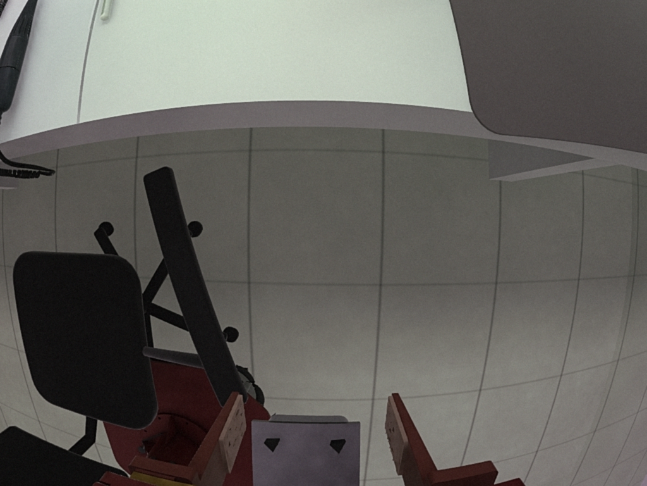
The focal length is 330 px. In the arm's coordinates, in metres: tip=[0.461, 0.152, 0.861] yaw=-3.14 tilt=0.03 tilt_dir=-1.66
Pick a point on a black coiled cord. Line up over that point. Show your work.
Black coiled cord: at (6, 171)
Where the gripper would land: (321, 251)
Offset right in the picture ≈ -0.375 m
Offset up in the picture ≈ 0.166 m
Picture right, in the arm's axes = (cos(yaw), sin(yaw)) = (cos(-3.14), sin(-3.14)) = (-1.000, -0.002)
Picture up, in the arm's axes = (-sin(yaw), cos(yaw)) = (0.002, -1.000)
Move = offset right × picture right + offset up × picture up = -0.375 × (-1.000, -0.002) + 0.166 × (0.002, -1.000) = (0.375, -0.165) m
New position = tip + move = (0.461, 0.152) + (0.375, -0.165) = (0.836, -0.013) m
Distance to move = √(0.375² + (-0.165)²) = 0.410 m
Lined up before the move (within 0.02 m)? 0.410 ≥ 0.02, so no
